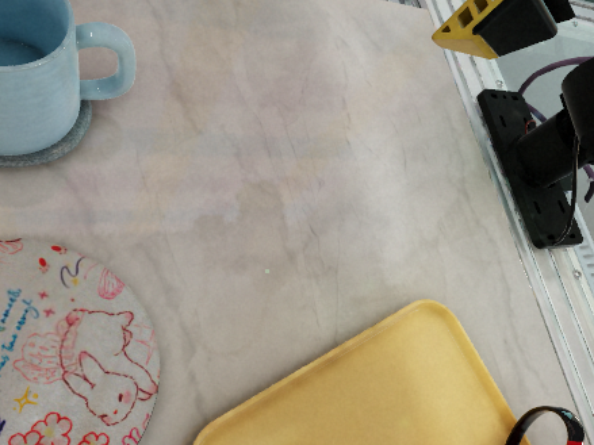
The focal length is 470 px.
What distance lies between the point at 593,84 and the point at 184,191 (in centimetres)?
37.9

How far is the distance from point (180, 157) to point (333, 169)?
0.147 metres

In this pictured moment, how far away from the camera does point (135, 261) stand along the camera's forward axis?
0.340m

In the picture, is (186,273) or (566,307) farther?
(566,307)

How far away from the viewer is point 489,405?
41.6 cm

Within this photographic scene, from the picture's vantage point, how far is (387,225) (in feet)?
1.507

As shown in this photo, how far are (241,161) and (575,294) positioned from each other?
395 mm

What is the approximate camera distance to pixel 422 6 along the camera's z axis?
648mm

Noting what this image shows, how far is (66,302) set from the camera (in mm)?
307

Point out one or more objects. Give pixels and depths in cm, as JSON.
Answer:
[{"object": "blue cup", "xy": [23, 79], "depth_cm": 27.3}, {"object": "small blue-grey round coaster", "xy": [77, 134], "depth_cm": 35.5}, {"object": "colourful patterned round coaster", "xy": [61, 380], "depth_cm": 28.7}]

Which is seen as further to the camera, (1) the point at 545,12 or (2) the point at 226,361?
(2) the point at 226,361

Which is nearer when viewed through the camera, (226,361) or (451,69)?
(226,361)

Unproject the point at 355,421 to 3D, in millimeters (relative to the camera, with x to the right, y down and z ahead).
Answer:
(44, 151, 357)

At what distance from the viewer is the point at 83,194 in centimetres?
34.4

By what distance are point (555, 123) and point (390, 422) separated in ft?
1.140

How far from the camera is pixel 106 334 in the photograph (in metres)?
0.309

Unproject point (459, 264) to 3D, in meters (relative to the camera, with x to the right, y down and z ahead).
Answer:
(0.160, 0.042, 0.479)

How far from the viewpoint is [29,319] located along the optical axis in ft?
0.962
